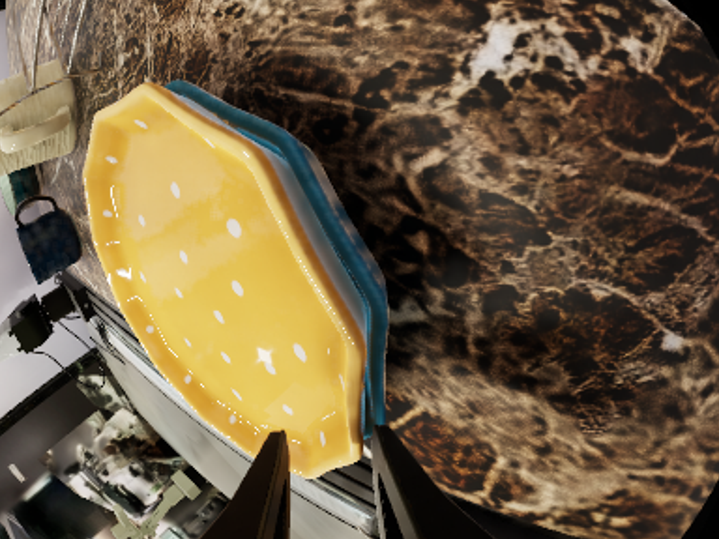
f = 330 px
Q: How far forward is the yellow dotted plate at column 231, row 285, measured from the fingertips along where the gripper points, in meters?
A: 0.049 m
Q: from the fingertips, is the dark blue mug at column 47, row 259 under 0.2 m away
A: no
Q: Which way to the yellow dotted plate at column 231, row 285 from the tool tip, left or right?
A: left
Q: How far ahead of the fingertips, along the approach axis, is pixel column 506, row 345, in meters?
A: 0.012 m
